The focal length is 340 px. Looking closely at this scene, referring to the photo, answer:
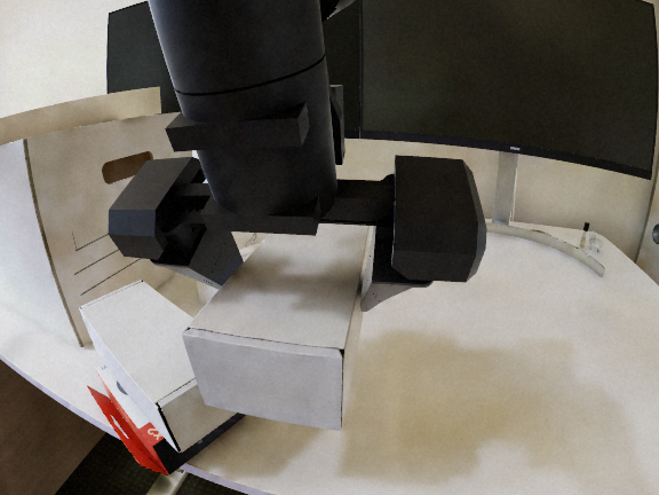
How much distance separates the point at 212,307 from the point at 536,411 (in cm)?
31.0

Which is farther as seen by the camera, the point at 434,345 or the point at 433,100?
the point at 433,100

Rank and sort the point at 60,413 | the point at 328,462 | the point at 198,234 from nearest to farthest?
the point at 198,234, the point at 328,462, the point at 60,413

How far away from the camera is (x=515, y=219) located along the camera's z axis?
806 mm

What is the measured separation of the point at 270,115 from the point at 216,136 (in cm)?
2.0

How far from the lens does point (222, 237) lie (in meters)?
0.196

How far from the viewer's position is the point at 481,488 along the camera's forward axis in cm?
20.3

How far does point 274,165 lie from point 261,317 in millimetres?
77

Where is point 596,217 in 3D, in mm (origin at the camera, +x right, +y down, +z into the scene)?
(734, -84, 737)

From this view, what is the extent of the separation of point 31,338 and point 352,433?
1.479ft

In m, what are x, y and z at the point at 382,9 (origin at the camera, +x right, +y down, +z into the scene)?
(0.106, -0.464, 0.552)

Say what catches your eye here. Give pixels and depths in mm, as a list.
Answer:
- monitor (465,53): 529 mm
- small white box (280,350): 138 mm

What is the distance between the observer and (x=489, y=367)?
33.3 cm

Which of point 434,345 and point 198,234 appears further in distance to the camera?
point 434,345

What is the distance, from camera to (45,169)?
0.274 m

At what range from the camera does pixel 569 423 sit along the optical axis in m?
0.244

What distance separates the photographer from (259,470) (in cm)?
22.8

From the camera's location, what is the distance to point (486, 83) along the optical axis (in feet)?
1.752
